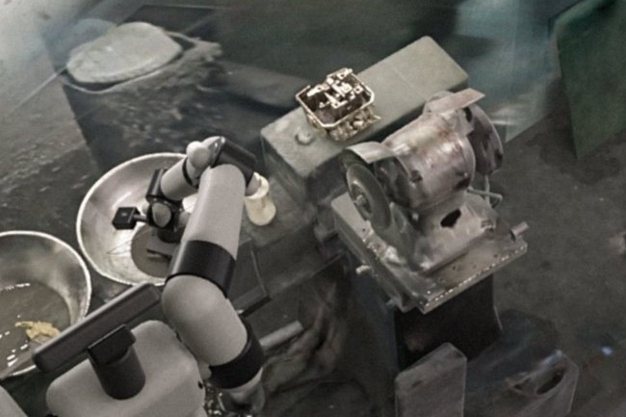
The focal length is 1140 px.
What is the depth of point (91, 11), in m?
2.122
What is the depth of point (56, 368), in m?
1.422
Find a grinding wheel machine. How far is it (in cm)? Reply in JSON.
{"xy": [408, 164], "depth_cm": 195.9}
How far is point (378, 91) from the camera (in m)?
2.339
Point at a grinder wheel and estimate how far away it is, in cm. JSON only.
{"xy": [373, 197], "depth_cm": 196.6}
